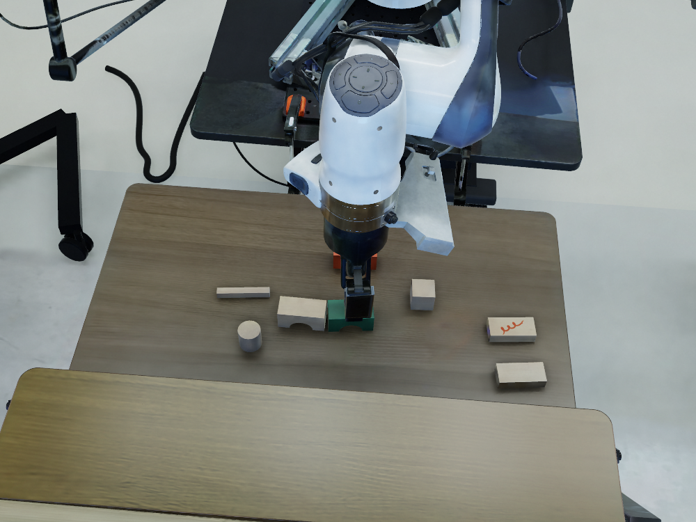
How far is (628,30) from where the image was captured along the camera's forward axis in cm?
266.7

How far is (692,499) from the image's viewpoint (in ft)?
5.651

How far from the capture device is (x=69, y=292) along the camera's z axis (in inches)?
79.05

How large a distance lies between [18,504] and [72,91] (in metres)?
1.830

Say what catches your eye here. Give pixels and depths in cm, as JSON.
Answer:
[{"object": "natural wooden arch block", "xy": [314, 310], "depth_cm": 110.3}, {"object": "wooden brick", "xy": [520, 330], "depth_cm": 111.0}]

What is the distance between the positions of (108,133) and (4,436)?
1589 mm

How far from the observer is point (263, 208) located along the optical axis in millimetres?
1248

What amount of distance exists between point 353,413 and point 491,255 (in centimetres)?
40.0

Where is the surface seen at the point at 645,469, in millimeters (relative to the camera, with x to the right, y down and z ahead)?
(610, 427, 1761)

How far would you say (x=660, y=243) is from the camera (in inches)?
84.11

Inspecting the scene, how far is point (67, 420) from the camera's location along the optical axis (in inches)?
34.92

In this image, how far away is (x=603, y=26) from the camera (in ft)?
8.786

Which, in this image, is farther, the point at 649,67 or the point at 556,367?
the point at 649,67

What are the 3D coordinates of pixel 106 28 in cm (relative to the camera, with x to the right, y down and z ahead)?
(-73.8, -71.0, 262.4)

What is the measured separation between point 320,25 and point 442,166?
31.41 inches

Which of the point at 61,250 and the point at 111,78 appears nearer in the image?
the point at 61,250

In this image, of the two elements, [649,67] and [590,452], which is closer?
[590,452]

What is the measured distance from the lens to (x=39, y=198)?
2.190 metres
